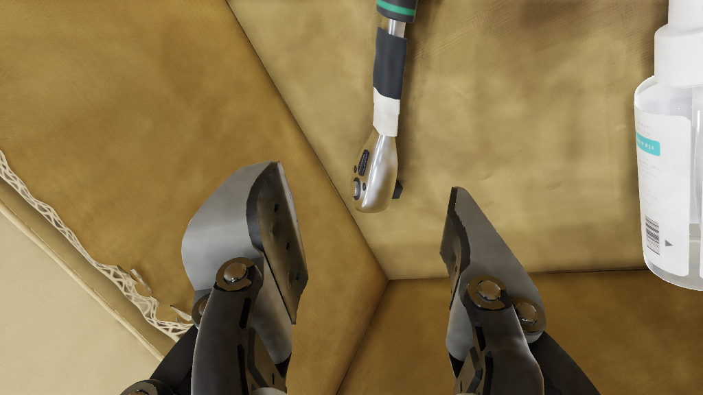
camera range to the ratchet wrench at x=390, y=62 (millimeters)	168
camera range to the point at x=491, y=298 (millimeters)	77
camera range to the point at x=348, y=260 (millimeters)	263
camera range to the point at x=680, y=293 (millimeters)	179
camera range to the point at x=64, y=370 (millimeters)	142
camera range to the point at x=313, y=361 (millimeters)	217
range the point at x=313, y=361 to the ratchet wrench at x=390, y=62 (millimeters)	180
